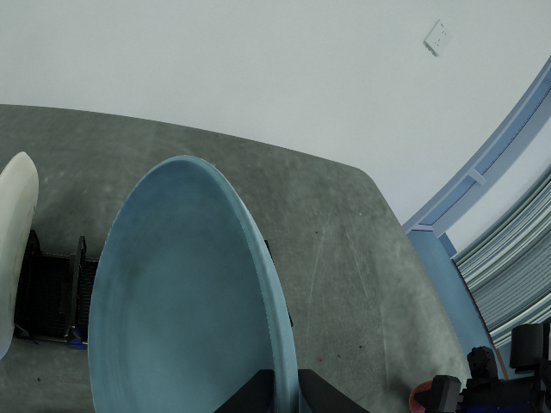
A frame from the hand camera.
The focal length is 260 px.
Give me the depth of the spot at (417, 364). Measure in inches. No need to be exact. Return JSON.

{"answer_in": 15}

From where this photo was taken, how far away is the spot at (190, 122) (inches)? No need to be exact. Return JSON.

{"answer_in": 22}

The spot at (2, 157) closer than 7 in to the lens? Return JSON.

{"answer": false}

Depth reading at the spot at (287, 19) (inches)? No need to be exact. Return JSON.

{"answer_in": 16}

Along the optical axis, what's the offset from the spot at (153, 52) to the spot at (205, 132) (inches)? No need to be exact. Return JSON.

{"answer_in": 7}

